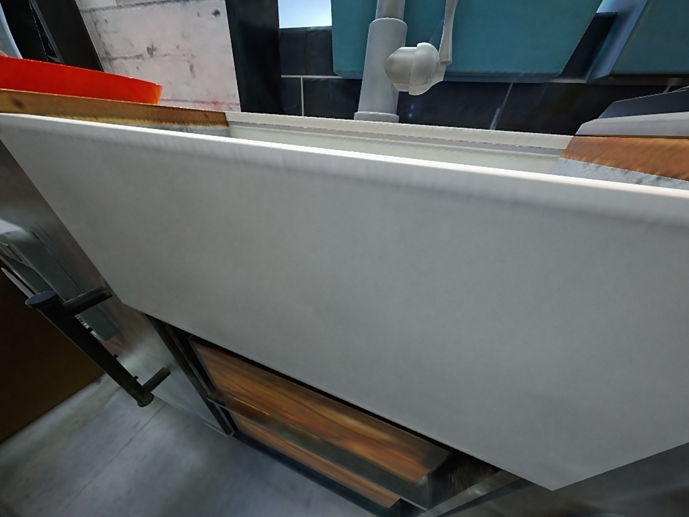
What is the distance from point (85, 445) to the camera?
0.41 meters

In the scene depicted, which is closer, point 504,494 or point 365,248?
point 365,248

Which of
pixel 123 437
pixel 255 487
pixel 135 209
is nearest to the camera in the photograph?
pixel 135 209

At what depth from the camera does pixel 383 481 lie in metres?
0.25

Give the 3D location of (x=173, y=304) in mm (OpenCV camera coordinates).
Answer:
(-128, 35, 152)

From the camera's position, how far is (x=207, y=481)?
376 mm

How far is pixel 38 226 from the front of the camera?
0.19m

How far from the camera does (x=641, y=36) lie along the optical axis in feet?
0.54

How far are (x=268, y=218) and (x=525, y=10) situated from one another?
11.54 inches

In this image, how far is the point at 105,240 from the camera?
0.14 metres

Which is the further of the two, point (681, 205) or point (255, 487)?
point (255, 487)

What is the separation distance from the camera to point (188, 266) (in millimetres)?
118

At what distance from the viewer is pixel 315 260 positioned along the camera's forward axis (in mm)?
83

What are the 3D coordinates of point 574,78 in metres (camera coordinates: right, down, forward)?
(0.238, -0.186, 0.210)

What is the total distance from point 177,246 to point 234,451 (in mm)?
516

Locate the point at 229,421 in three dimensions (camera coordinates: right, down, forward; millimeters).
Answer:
(-209, 296, 370)

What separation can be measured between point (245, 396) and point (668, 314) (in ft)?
1.13

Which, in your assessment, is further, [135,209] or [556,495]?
[556,495]

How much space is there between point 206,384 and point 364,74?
43.9 cm

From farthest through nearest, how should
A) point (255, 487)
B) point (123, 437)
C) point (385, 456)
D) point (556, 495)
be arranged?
point (123, 437) → point (255, 487) → point (385, 456) → point (556, 495)

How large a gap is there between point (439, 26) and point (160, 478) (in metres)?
0.79

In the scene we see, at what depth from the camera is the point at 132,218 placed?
113 millimetres

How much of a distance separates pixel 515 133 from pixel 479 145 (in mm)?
24
